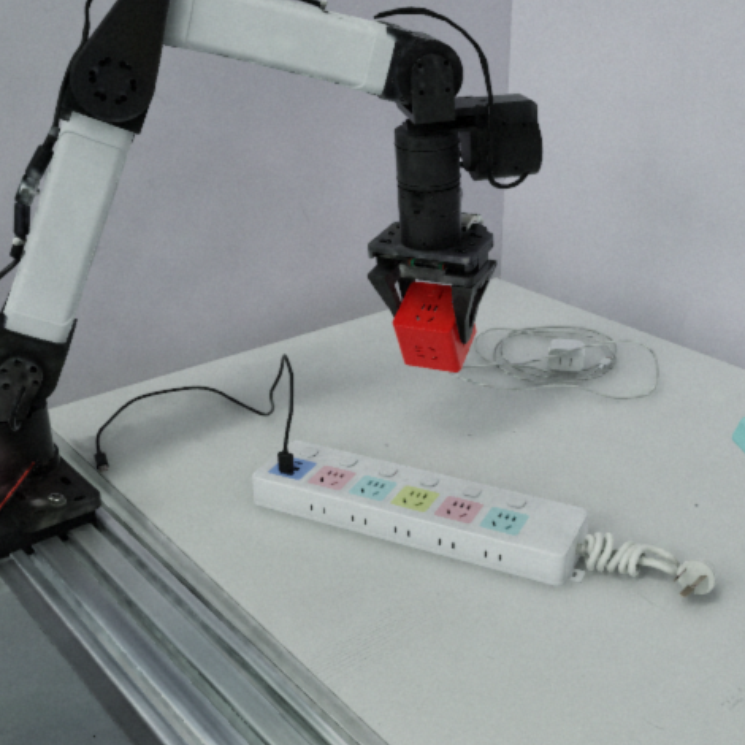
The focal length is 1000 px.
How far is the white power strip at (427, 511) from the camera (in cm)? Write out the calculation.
Actual size ≈ 41.2 cm
Endpoints: (257, 469), (714, 583)
Size in the image = √((714 − 257)² + (583 − 469)²) = 471 px
Distance from the camera = focal length × actual size ÷ size in the image = 1000 × 41.2 ÷ 471 = 87.5 cm
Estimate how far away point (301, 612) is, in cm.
78.7
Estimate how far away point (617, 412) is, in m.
1.108
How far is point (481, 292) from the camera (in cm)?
94.7
